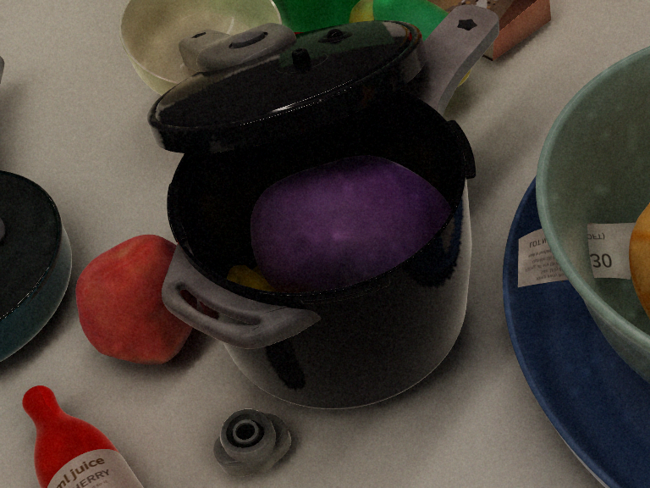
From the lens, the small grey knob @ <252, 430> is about 41 centimeters away.
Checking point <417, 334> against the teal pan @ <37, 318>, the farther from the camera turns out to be the teal pan @ <37, 318>.
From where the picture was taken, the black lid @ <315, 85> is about 40 centimeters away.
